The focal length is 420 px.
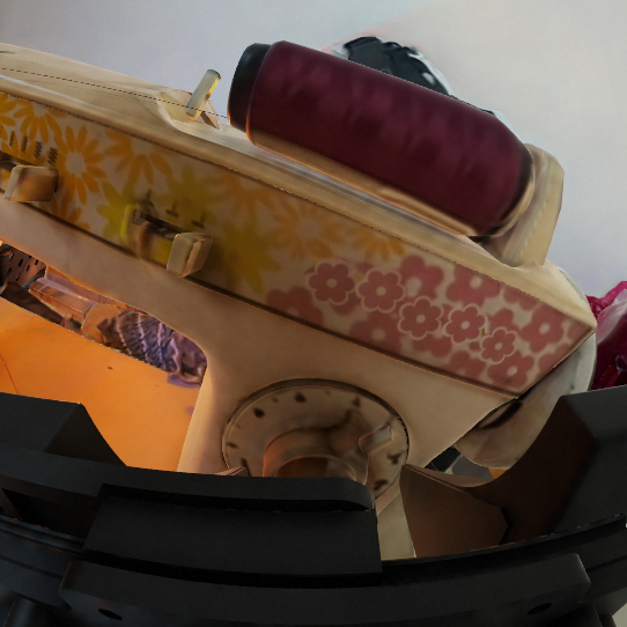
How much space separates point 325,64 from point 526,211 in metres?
0.09

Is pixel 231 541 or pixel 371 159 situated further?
pixel 371 159

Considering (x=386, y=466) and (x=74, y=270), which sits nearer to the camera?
(x=74, y=270)

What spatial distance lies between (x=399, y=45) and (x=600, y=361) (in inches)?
15.95

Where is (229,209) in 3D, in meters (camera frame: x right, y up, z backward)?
(-0.026, 0.031, -0.125)

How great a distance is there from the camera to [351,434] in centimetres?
16.1

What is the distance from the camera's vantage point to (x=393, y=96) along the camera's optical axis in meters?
0.13

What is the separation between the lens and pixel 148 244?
13.2 cm

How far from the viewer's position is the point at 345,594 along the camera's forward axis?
30mm

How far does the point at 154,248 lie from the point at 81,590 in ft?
0.39

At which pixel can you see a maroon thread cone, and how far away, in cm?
(390, 152), 13.2 cm

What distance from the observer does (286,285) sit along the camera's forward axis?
5.32 inches

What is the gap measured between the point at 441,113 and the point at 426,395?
0.344ft

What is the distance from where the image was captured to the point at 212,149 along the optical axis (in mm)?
118

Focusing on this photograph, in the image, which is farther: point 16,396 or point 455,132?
point 455,132

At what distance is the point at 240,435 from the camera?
0.552 ft

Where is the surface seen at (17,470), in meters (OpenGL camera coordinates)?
(-0.035, -0.019, -0.039)

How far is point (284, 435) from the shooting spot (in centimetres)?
15.9
